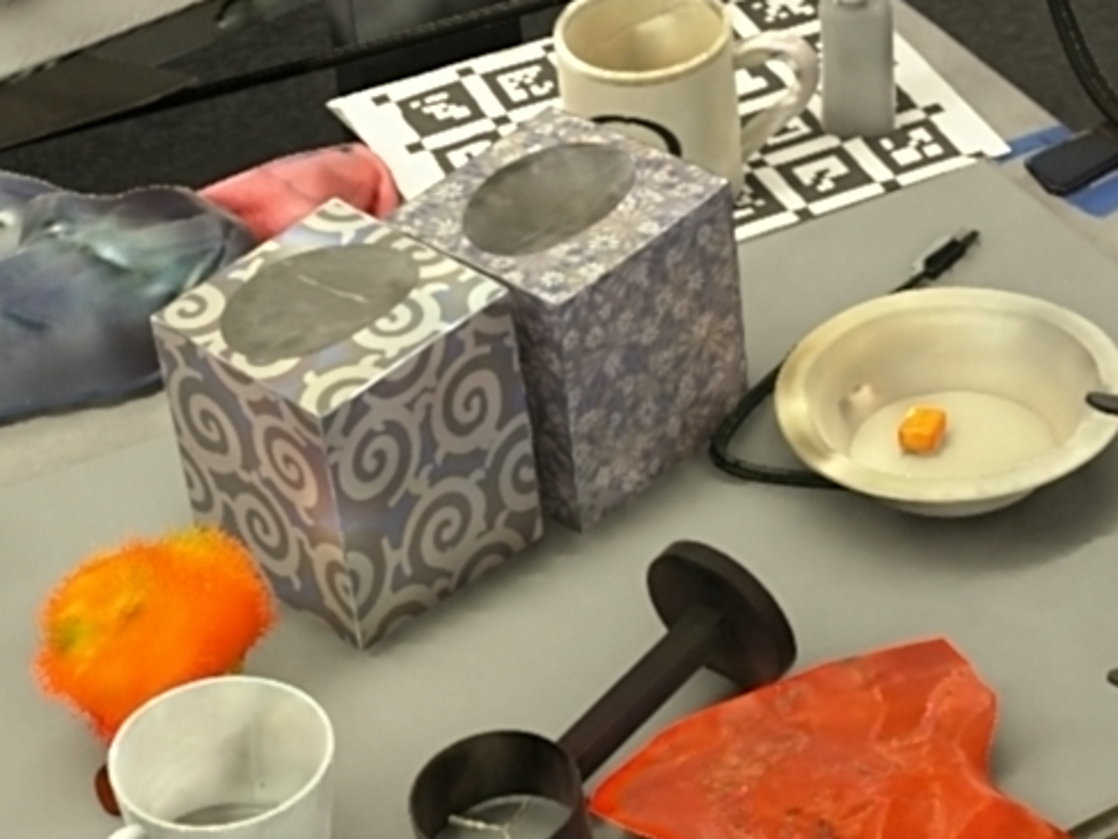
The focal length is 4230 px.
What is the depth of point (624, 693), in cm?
173.0
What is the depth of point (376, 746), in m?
1.776
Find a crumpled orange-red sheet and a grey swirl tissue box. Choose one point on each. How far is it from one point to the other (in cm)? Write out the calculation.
Crumpled orange-red sheet: at (819, 826), depth ~ 167.5 cm
Grey swirl tissue box: at (386, 363), depth ~ 177.2 cm
Gap in the image plane ~ 25.1 cm
Depth gap = 177.2 - 167.5 = 9.7 cm
Distance = sqrt(gap in the image plane**2 + depth gap**2) = sqrt(25.1**2 + 9.7**2) = 26.9 cm
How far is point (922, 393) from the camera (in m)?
1.931
